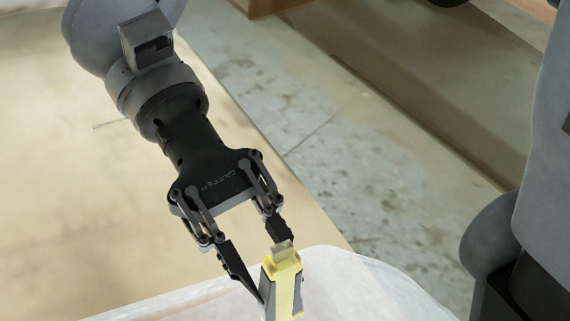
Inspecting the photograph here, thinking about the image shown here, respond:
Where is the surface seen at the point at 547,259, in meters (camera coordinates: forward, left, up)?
(0.748, -0.286, -0.108)

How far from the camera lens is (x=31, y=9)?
1237 millimetres

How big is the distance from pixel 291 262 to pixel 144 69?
21.9cm

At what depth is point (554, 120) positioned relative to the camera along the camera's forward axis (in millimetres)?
662

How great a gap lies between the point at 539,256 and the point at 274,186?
1.129 ft

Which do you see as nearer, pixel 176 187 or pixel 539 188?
pixel 176 187

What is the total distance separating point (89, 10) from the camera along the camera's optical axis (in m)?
0.630

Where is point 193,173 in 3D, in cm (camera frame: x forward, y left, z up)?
(59.7, 7.9, -1.1)

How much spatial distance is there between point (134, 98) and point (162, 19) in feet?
0.260

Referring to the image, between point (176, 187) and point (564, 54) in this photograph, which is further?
point (564, 54)

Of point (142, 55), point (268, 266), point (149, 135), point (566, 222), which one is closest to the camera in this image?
point (268, 266)

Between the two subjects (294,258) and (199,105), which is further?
(199,105)

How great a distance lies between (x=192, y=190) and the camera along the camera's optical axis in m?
0.583

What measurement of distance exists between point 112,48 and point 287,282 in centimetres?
26.9

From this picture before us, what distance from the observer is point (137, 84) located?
0.612m

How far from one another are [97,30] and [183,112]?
0.370 feet

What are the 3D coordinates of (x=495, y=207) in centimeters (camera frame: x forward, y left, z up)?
(86.9, -26.7, -5.9)

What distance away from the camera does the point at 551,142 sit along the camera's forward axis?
2.203 ft

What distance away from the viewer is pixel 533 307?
0.813m

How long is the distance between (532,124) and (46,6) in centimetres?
90.4

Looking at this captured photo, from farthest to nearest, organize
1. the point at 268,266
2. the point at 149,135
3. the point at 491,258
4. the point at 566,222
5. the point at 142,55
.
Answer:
the point at 491,258
the point at 566,222
the point at 149,135
the point at 142,55
the point at 268,266

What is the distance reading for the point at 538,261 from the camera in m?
0.762

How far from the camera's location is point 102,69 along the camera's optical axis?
646mm
